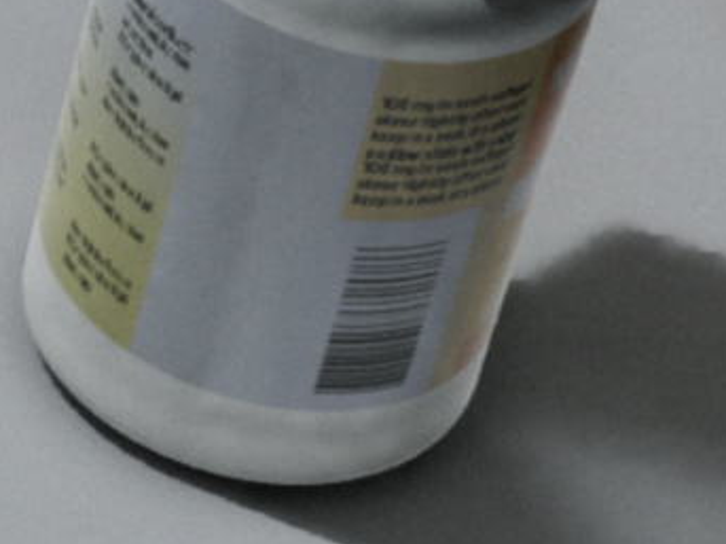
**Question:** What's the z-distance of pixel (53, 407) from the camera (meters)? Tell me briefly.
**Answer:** Roughly 0.767 m.

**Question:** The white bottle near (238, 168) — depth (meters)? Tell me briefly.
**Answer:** Roughly 0.733 m.

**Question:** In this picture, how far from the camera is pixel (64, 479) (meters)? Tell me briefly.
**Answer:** 0.758 m, roughly.

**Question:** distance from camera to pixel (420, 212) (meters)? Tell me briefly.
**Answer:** Approximately 0.737 m.

